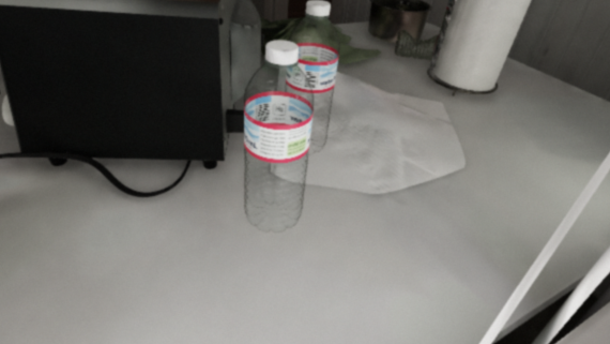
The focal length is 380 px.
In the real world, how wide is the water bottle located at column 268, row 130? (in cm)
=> 6.0
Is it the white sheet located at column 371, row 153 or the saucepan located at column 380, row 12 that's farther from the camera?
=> saucepan
